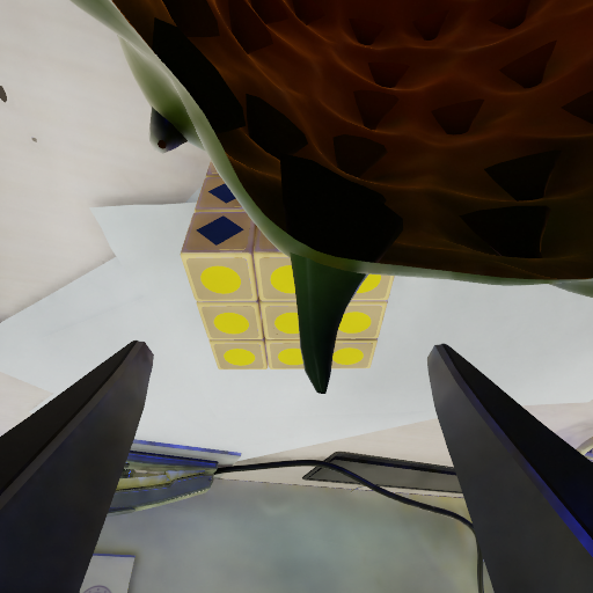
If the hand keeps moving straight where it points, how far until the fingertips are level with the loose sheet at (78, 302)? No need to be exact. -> 7cm
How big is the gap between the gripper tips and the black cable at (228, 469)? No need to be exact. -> 35cm
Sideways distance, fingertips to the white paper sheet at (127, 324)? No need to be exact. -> 10cm left
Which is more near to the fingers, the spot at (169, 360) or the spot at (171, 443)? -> The spot at (169, 360)
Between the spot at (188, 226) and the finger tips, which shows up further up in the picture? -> The spot at (188, 226)
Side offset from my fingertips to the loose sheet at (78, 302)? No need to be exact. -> 12cm left
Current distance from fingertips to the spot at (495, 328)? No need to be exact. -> 15cm
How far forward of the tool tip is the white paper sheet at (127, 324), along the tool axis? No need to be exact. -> 7cm
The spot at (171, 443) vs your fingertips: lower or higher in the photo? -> Lower
